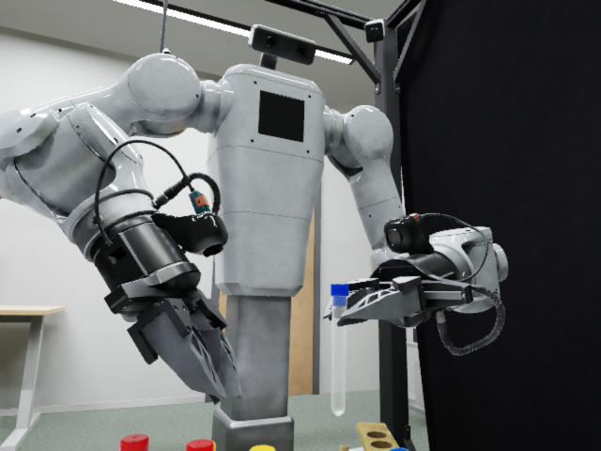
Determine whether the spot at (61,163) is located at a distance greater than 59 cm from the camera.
no
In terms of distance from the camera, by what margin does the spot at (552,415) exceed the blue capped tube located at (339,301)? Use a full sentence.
The depth gap between the blue capped tube located at (339,301) and the farther spot at (552,415) is 80.8 cm.
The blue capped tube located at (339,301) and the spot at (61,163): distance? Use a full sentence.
The real-world distance between the blue capped tube located at (339,301) and the spot at (61,163) is approximately 27.1 cm.
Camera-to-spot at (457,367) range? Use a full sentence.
Relative to the camera, the spot at (457,367) sits at a depth of 151.3 cm.
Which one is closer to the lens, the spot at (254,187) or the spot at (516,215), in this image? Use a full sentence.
Measured from the camera, the closer of the spot at (254,187) and the spot at (516,215) is the spot at (254,187).
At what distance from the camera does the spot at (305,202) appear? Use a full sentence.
The camera is separated from the spot at (305,202) by 74.0 cm.
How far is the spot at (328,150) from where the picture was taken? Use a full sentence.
The spot at (328,150) has a depth from the camera of 82.2 cm.
